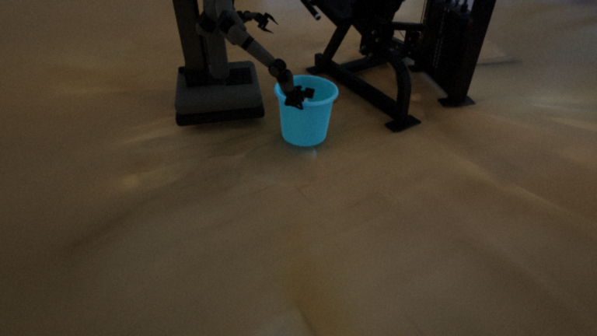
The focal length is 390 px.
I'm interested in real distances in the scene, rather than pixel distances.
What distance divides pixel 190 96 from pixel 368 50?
102.4cm

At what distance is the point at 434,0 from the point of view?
247.6cm

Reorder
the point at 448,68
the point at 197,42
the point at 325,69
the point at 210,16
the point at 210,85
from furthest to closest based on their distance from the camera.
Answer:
the point at 325,69 → the point at 448,68 → the point at 210,85 → the point at 197,42 → the point at 210,16

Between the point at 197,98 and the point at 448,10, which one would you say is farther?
the point at 448,10

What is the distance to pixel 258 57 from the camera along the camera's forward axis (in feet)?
5.46

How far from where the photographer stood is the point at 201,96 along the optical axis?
6.938ft

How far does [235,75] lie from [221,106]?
0.27m

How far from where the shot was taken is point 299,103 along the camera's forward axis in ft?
5.88

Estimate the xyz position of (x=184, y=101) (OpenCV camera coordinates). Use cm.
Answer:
(-60.6, -35.4, 208.5)

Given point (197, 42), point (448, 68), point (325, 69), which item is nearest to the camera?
point (197, 42)

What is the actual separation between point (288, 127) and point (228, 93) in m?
0.41

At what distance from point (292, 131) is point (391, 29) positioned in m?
0.79

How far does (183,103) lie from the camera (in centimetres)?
208.3

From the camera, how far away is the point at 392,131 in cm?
218.9

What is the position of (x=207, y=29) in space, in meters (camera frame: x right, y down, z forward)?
(-0.442, -0.671, 1.895)

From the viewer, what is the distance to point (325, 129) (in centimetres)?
203.5

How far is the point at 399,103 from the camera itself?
7.098 feet

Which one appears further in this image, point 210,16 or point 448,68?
point 448,68

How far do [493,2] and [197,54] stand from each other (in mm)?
1579

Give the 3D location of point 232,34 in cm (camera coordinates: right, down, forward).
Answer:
(-27.3, -55.4, 162.8)

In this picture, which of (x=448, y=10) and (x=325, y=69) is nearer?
(x=448, y=10)

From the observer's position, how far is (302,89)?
2.12 meters

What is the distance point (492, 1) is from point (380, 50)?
60.9 centimetres
